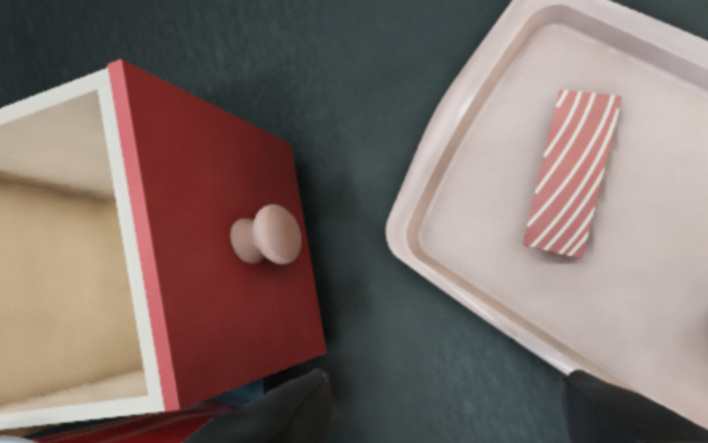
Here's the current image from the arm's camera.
Q: distance from camera to the surface at (330, 286) in millimeters? Leave out the unit.
A: 226
Q: From the viewpoint of this shot, is the surface at (143, 324) under 300 mm away?
A: yes
Q: Given the surface at (374, 208) and the surface at (567, 363), return the one closer to the camera.
A: surface at (567, 363)
Q: Compare the depth of the surface at (478, 126) and the surface at (49, 412); which is closer to the camera?
A: surface at (49, 412)
Q: i need the depth for the surface at (645, 330)
Use millimeters. Leave out the unit.
A: 146
